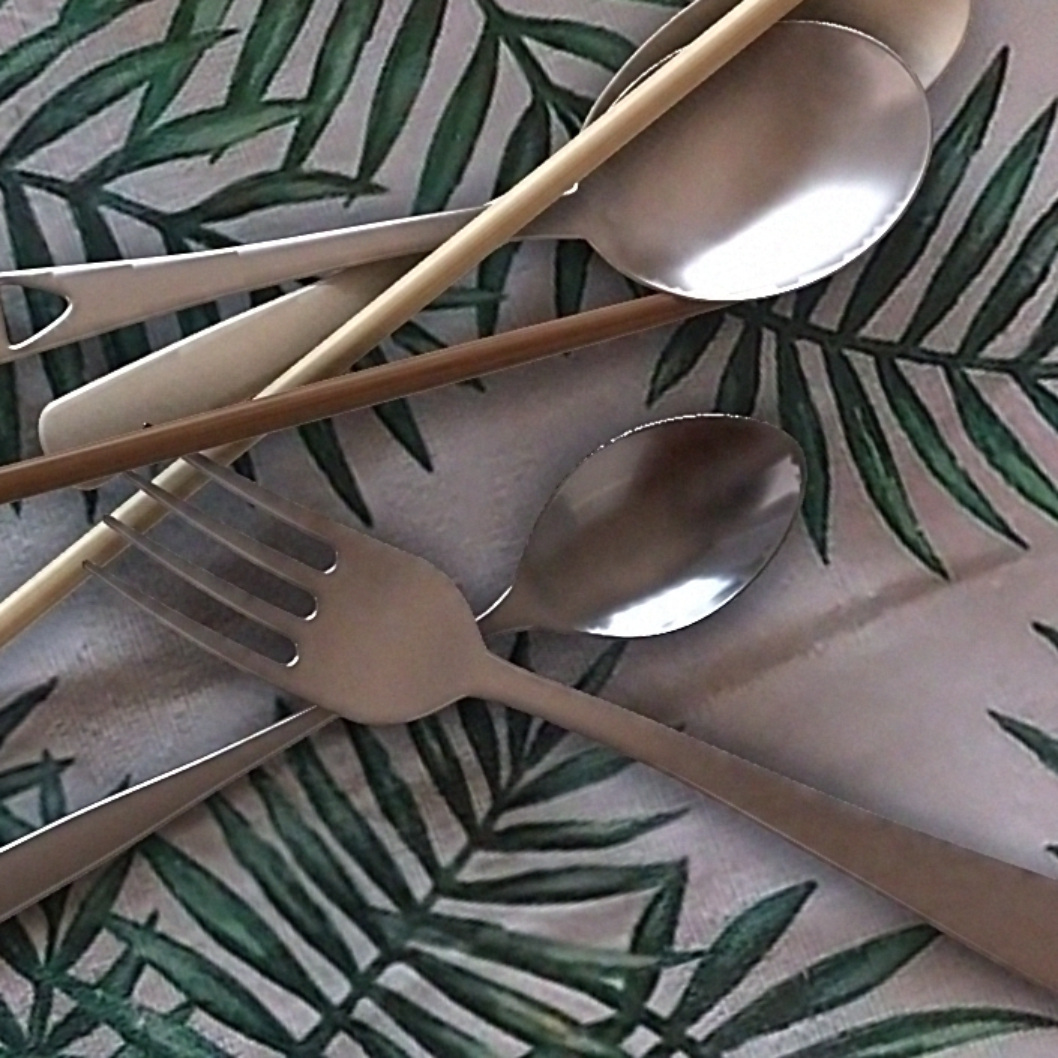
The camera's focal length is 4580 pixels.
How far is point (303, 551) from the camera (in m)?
0.701
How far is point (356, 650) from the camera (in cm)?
69.2
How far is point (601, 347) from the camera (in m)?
0.711
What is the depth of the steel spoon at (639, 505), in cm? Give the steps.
Real size ~ 3.2 cm
Endpoints: (639, 427), (641, 639)
Size in pixels = sqrt((641 - 639)**2 + (639 - 427)**2) = 212 px
Depth = focal length * real size / size in pixels = 4580 * 3.2 / 212 = 69.1 cm
